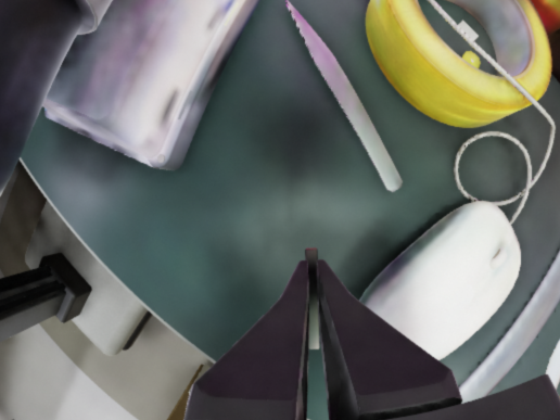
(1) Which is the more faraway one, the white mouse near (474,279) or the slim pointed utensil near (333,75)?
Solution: slim pointed utensil
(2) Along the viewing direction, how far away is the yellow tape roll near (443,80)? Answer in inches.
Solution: 4.4
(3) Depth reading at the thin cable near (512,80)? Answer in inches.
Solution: 4.0
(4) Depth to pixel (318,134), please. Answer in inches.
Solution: 6.1
